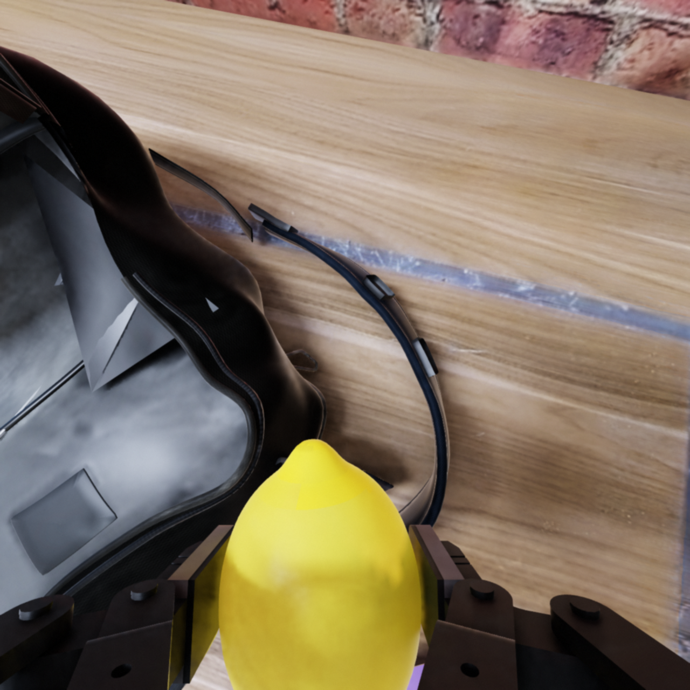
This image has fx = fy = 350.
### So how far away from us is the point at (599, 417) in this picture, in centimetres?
~29.2 cm.

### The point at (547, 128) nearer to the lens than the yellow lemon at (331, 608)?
No.

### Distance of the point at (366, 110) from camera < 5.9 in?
No.

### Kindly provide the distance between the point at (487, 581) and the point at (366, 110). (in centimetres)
~42.3 cm.

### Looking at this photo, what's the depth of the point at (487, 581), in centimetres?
~7.9 cm.

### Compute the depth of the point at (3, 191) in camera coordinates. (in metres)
~0.303 m.

